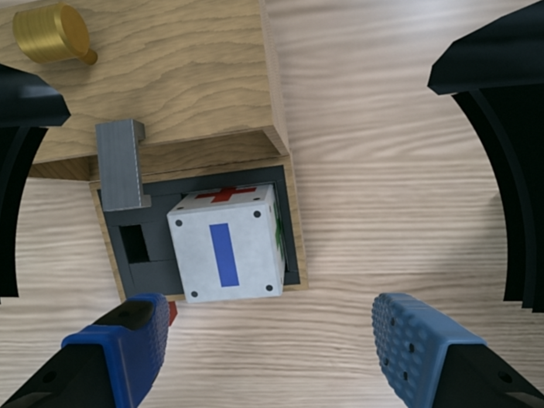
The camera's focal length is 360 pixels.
Before approaching the surface at x=4, y=363, how far must I move horizontally and vertically to be lined up?
Options: right 19.7 cm and up 14.8 cm | left 19.7 cm and up 14.8 cm | left 19.7 cm and down 14.8 cm | right 19.7 cm and down 14.8 cm
Answer: left 19.7 cm and down 14.8 cm
Horizontal alignment with the surface at x=96, y=29 requires moving which way, left or right?
Options: left | right
Answer: left
How far forward, along the gripper's axis, is the surface at x=404, y=130 from the tips of the jaws?
Options: 10.0 cm | 4.7 cm
Answer: 10.0 cm
How far ahead, along the approach direction, is the surface at x=96, y=29 from the gripper fingers?
Options: 3.0 cm | 5.0 cm | 8.2 cm | 1.9 cm
Answer: 3.0 cm
Find the depth of the surface at x=4, y=363.
Options: 39.4 cm | 27.2 cm | 18.8 cm
Answer: 27.2 cm
camera image wise should i go up or down to be aiming at the surface at x=404, y=130
Options: down | up
Answer: up
is the surface at x=404, y=130 on the gripper's right side
Options: Yes | No
Answer: Yes
The surface at x=96, y=29: does the gripper go up or down in its camera picture to point straight at it?
Options: up | down
Answer: up
